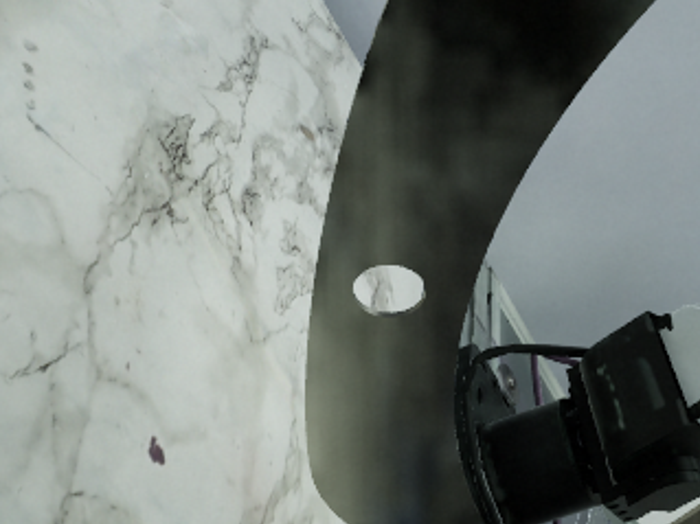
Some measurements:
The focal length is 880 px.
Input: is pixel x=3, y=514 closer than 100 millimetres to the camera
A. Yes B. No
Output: B
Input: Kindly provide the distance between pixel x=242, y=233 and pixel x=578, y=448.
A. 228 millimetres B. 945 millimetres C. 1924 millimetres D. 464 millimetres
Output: A
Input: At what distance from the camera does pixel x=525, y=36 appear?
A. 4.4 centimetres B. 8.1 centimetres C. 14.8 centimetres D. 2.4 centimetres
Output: B
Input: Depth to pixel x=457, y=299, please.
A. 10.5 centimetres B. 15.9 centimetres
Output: A
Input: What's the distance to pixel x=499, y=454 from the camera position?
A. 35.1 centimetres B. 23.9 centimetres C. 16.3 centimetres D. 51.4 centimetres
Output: D
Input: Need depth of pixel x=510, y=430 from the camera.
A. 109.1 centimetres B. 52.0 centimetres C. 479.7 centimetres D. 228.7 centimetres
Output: B
